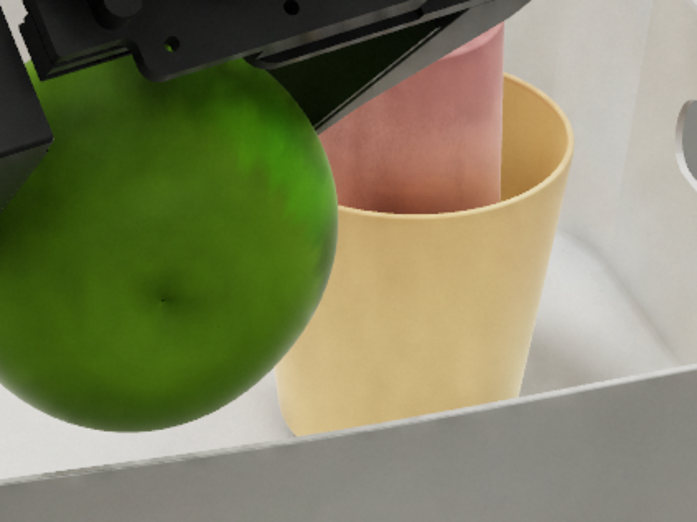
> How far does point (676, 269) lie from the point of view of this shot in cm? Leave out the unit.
69.8
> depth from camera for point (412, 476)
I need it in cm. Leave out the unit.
54.0
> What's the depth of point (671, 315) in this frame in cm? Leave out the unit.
70.2
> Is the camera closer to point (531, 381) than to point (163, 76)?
no
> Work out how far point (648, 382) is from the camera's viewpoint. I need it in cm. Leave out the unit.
54.6
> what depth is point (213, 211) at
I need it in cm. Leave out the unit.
46.1
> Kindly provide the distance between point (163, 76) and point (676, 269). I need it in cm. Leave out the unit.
31.7
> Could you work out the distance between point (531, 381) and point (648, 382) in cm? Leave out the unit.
14.9
